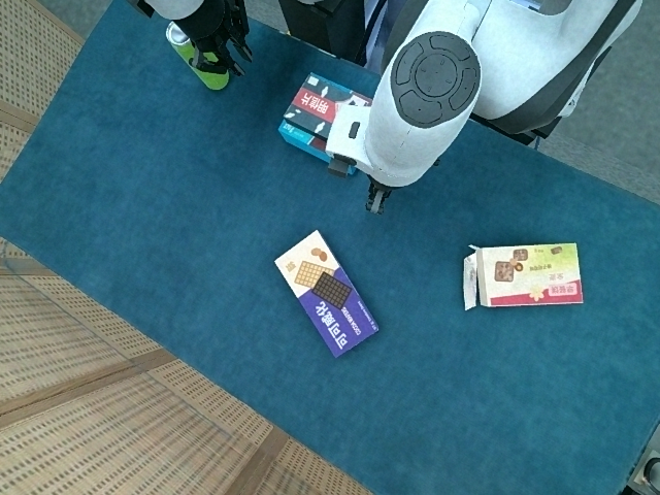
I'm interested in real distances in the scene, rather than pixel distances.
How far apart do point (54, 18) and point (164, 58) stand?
1011mm

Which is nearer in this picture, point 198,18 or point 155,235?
point 198,18

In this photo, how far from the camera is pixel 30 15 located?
1.23 meters

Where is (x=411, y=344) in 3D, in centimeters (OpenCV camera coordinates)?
(15.5, 18.4, 63.9)

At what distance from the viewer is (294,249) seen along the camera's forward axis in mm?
638

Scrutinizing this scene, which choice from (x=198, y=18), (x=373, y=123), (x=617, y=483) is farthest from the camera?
(x=617, y=483)

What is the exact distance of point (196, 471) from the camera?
0.90 meters

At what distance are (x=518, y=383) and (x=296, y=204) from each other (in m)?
0.53

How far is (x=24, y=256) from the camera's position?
1134 millimetres

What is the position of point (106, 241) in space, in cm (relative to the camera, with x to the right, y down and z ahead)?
(-49.3, -1.3, 74.6)

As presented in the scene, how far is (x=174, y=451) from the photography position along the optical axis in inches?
35.87

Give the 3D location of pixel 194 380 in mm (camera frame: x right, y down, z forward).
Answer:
(-501, 490, 1250)

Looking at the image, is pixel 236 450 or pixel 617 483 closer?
pixel 617 483

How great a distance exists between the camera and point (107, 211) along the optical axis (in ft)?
2.47

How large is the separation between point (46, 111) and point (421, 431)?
1.08 m

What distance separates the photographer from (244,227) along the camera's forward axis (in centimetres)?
70.6

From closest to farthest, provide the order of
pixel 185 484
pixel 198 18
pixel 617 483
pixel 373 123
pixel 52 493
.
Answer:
1. pixel 373 123
2. pixel 198 18
3. pixel 617 483
4. pixel 52 493
5. pixel 185 484

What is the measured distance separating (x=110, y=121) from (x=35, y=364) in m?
0.65

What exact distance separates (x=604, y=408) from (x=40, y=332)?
1355mm

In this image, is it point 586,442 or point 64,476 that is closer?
point 586,442

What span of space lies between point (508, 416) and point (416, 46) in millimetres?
626

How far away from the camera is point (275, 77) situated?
72.8cm

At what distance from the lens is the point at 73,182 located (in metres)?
0.77
